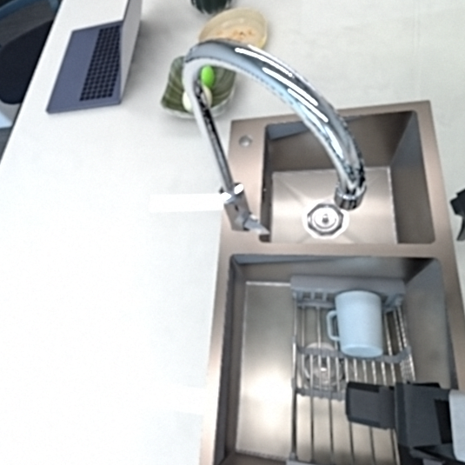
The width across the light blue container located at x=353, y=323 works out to 4.3 inches.
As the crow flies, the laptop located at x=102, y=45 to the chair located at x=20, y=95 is 34.6 inches.
